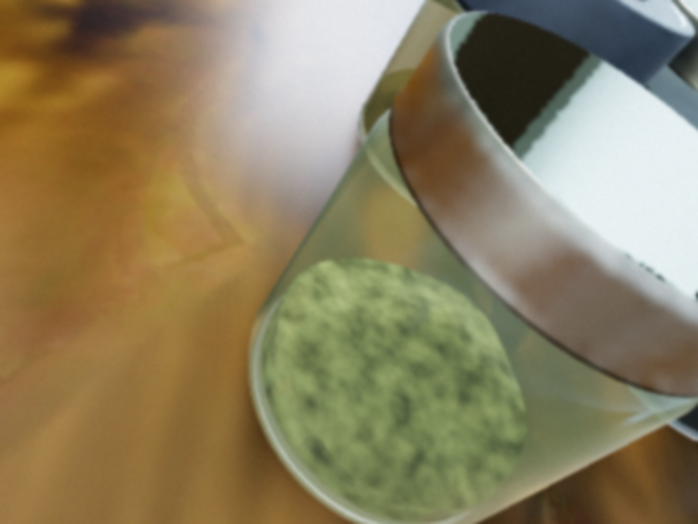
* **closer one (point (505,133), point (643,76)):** Point (505,133).
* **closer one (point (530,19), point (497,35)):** Point (497,35).
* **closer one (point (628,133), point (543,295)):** Point (543,295).
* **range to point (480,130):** 0.078 m.
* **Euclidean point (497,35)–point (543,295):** 0.052 m.
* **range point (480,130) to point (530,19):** 0.113 m.
